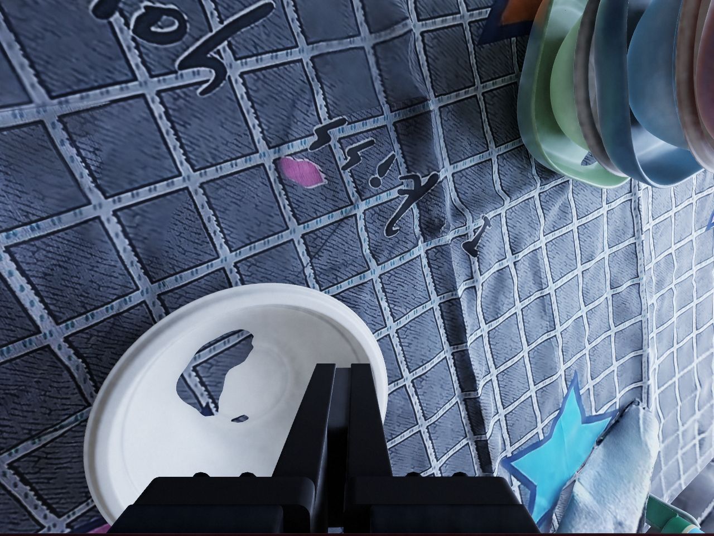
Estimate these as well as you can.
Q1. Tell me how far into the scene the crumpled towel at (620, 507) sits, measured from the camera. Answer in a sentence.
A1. Along the camera's viewing axis, the crumpled towel at (620, 507) is 37.4 centimeters out.

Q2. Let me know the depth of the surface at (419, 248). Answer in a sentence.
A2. From the viewpoint of this photo, the surface at (419, 248) is 24.8 centimeters away.

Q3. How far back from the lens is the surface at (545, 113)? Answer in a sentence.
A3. The surface at (545, 113) lies at roughly 27.5 centimeters from the camera.

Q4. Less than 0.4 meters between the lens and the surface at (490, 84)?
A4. Yes

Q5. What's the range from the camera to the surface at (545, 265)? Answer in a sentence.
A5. Seen from the camera, the surface at (545, 265) lies at a depth of 31.0 centimeters.

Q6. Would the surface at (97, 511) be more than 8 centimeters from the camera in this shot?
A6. Yes

